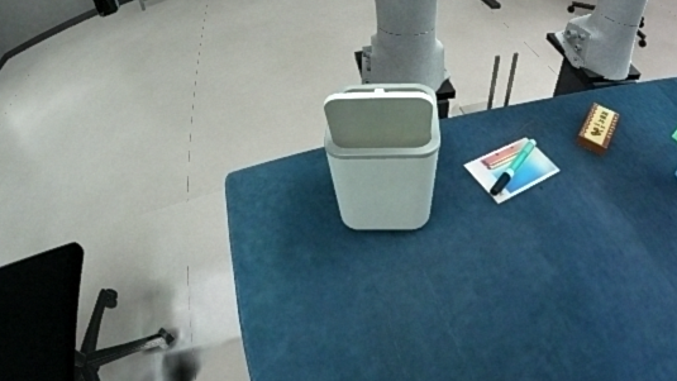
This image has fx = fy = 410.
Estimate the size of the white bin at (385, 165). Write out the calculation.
Actual size ≈ 20.3 cm
Edges: (382, 83), (382, 228)
Size in pixels = 228 - 83 = 145 px
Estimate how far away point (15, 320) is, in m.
0.74
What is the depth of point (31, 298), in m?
0.78
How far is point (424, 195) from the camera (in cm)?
53.0
